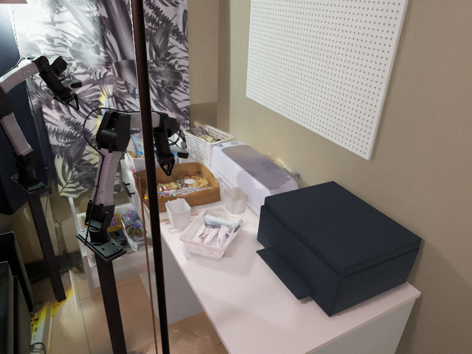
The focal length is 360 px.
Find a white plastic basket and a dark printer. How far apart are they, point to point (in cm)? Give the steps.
White plastic basket: at (210, 153), depth ≈ 181.7 cm
Dark printer: at (326, 235), depth ≈ 107.3 cm
Gap across the image ≈ 49.8 cm
Depth gap = 181.7 − 107.3 = 74.4 cm
Straight-line distance = √(gap across the image² + depth gap²) = √(49.8² + 74.4²) = 89.5 cm
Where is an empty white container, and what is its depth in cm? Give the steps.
Pixel: (182, 216)
Opposite edges: (176, 199), (183, 227)
Apparent size = √((183 − 176)² + (227 − 199)²) = 29 px
Real size ≈ 11.6 cm
Distance from the camera = focal length × real size ÷ apparent size = 360 × 11.6 ÷ 29 = 144.0 cm
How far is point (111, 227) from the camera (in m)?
1.863
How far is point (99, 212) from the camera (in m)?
1.210
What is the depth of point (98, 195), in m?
1.216
